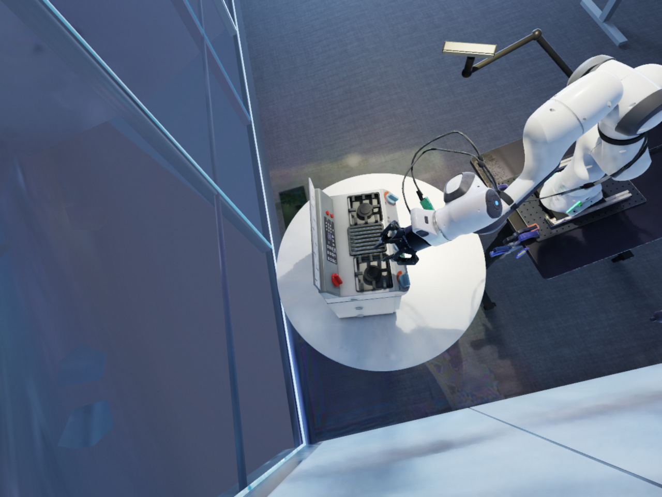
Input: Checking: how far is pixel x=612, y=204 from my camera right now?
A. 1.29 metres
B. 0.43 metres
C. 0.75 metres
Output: A
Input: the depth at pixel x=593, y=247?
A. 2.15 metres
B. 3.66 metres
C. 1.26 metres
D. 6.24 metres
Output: C
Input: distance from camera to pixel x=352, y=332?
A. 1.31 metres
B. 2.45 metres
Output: A
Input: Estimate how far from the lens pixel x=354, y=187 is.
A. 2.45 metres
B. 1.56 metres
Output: B
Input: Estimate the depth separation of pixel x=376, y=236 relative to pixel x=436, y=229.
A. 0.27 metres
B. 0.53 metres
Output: A
